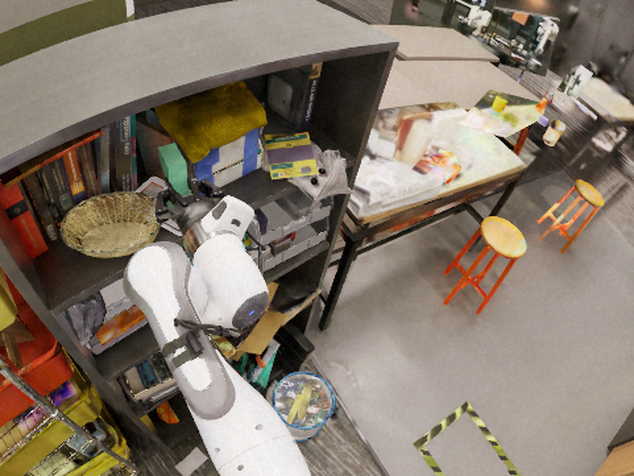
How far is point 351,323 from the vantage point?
2445mm

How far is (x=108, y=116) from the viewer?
20.09 inches

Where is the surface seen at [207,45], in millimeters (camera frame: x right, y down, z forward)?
(-204, -367, 676)

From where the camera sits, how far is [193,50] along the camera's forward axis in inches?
25.75

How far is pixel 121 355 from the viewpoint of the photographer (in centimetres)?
100.2

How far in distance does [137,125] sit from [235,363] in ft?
3.62

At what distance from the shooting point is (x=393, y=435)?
2.00 meters

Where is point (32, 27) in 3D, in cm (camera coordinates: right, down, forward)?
(-70.2, -55.2, 72.5)

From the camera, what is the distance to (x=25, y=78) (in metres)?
0.55

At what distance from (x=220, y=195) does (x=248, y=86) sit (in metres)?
0.55

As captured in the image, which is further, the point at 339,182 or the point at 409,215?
the point at 409,215

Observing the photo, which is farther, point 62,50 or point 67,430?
point 67,430

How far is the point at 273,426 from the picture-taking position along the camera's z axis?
1.462ft

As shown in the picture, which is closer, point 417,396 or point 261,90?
point 261,90

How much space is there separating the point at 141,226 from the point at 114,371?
0.46 m

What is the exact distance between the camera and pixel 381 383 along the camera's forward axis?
7.250 feet

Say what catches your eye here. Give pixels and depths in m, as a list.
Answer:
- wicker basket [117, 234]: 0.800 m
- green block [172, 157]: 0.724 m
- dark book [50, 228]: 0.731 m
- grey knitted animal [319, 185]: 1.006 m
- red book [12, 205]: 0.609 m

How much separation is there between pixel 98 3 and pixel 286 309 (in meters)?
1.23
